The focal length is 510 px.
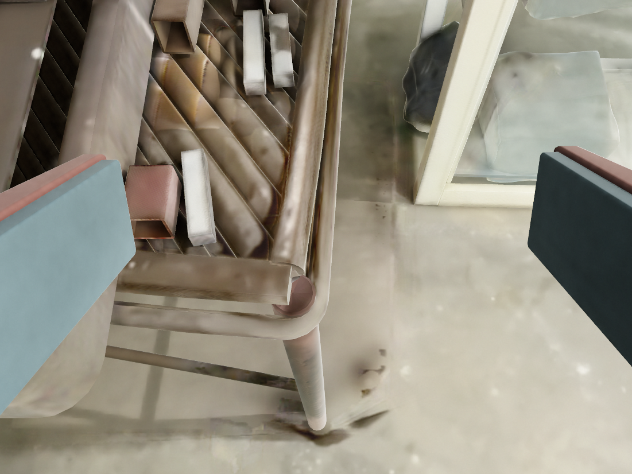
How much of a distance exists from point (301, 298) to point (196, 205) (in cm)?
8.3

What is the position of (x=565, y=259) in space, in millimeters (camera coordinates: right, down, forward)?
(42, 4, 83)

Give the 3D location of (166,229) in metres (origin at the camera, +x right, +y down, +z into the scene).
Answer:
(-0.089, -0.005, 0.304)

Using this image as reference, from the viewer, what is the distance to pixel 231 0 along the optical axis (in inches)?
14.73

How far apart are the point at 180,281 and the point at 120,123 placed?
100 millimetres

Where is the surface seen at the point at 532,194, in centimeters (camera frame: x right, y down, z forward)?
(38.6, -7.6, 88.9)

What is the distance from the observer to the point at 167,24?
0.374 m

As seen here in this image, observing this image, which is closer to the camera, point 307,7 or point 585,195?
point 585,195

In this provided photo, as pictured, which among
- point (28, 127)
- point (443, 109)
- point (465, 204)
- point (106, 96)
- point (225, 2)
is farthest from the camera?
point (465, 204)

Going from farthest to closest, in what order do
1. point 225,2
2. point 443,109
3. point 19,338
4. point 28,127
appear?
point 443,109, point 225,2, point 28,127, point 19,338

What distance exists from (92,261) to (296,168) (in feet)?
0.787

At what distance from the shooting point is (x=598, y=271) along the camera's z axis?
73 millimetres

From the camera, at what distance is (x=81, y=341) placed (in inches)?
9.99

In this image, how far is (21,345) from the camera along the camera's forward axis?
0.214 feet

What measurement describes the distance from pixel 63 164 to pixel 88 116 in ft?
0.709

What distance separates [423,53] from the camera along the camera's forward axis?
36.92 inches

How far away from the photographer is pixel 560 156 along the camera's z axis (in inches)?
3.48

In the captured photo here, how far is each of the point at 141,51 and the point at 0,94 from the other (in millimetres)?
86

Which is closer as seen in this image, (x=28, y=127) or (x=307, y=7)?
(x=28, y=127)

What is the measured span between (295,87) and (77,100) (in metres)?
0.141

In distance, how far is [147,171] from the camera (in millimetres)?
296

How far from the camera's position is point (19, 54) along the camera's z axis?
298 millimetres
